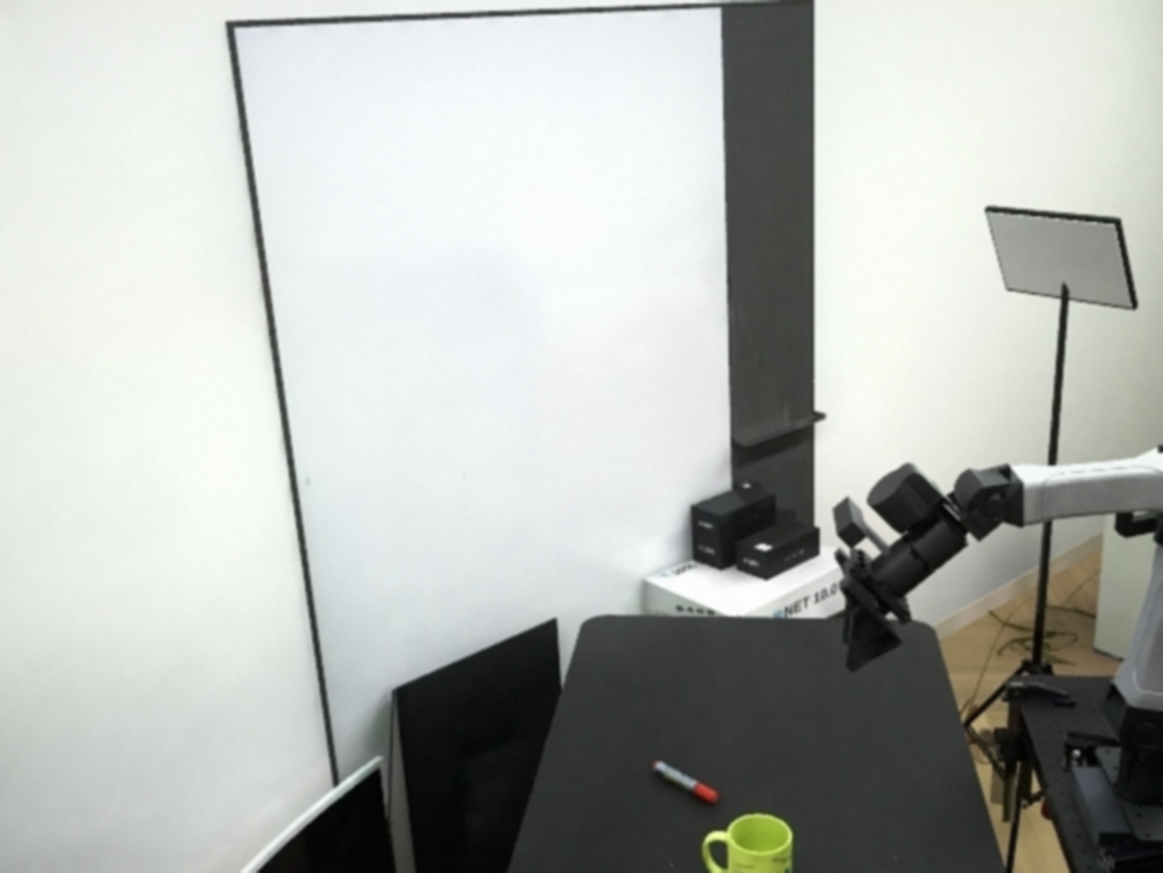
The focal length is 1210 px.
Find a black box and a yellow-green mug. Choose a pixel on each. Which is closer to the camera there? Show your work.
Black box: pixel (764, 557), depth ≈ 285.8 cm
Yellow-green mug: pixel (765, 835), depth ≈ 167.5 cm
Depths: 167.5 < 285.8
Answer: yellow-green mug
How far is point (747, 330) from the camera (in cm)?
298.9
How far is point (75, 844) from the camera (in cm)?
214.2
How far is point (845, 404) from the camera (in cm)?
331.0
